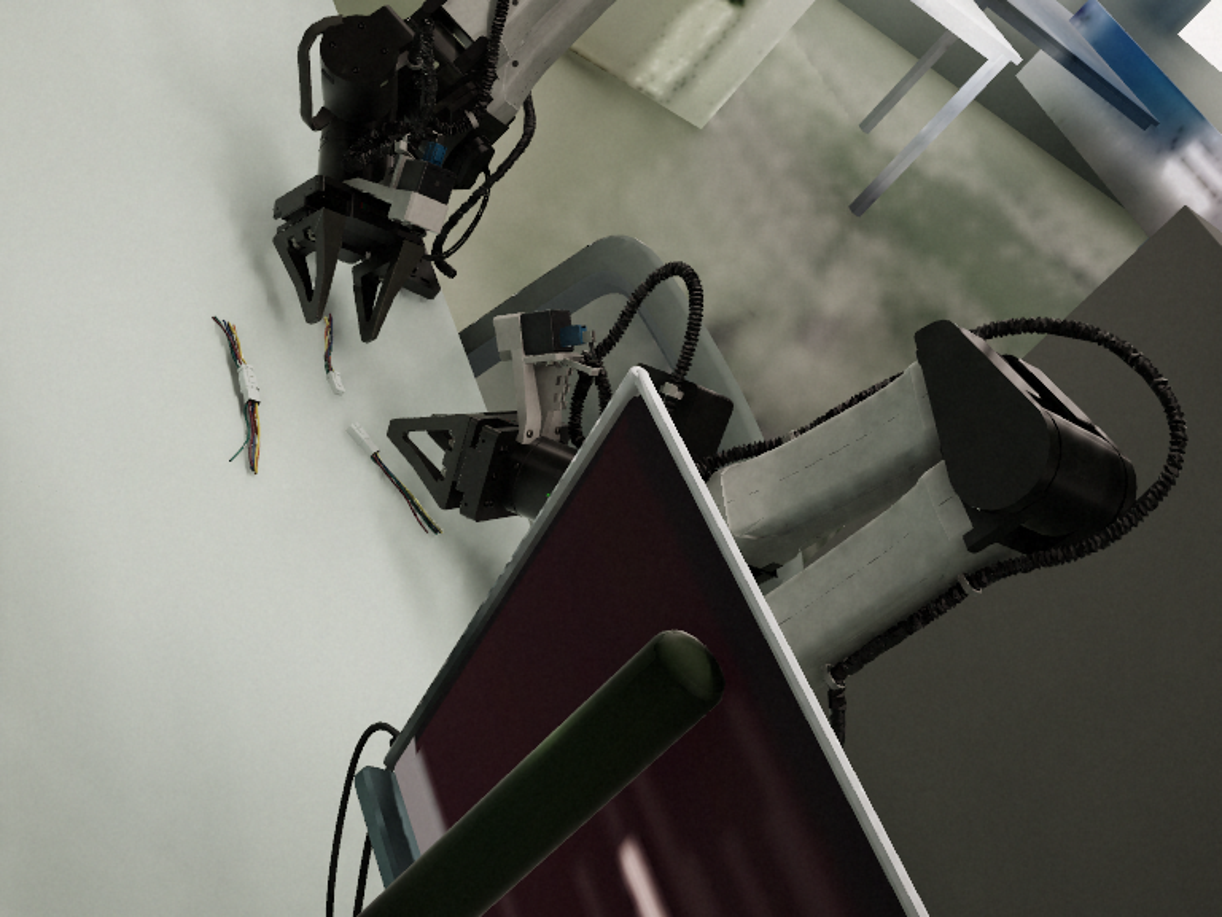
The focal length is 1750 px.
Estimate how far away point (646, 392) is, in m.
0.627
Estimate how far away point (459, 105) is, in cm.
135.3
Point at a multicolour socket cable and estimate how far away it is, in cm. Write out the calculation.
Location: (360, 433)
Opposite edges: (351, 425), (437, 534)
Apparent span = √((437 - 351)² + (534 - 425)²) = 139 px
Actual span ≈ 10.1 cm
Distance = focal length · actual span / apparent span = 1750 · 10.1 / 139 = 127.2 cm
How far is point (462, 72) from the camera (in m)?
1.347
